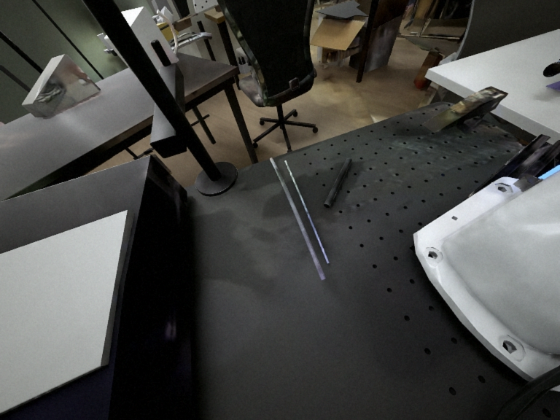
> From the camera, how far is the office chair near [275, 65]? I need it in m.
0.997
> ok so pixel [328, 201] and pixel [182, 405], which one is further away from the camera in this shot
pixel [328, 201]
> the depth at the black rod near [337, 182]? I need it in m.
0.289
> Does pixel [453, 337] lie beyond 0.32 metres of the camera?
No
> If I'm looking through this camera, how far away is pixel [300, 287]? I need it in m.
0.223
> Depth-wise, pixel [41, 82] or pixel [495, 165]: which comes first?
pixel [495, 165]
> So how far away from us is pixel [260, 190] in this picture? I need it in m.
0.319
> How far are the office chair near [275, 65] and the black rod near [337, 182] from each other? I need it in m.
1.071
